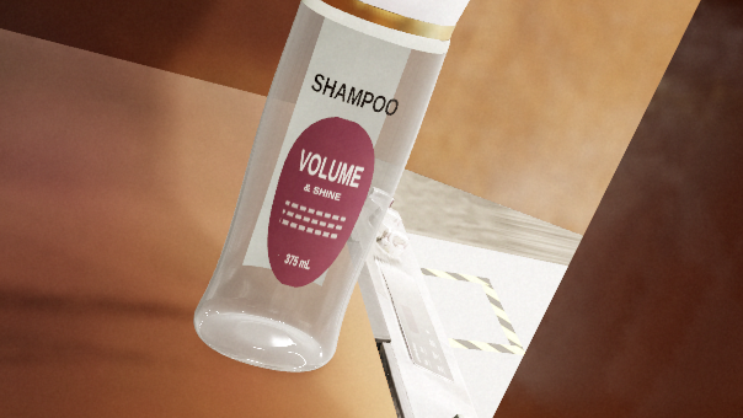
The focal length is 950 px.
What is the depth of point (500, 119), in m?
0.779
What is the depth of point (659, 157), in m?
0.318
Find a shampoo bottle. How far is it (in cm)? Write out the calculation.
Position in the image: (300, 198)
Edges: (249, 157), (388, 206)
Apparent span = sqrt((388 - 249)^2 + (206 - 157)^2) = 147 px
True span ≈ 6.6 cm
Distance = focal length * true span / apparent span = 950 * 6.6 / 147 = 42.7 cm
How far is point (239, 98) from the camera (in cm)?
73.7
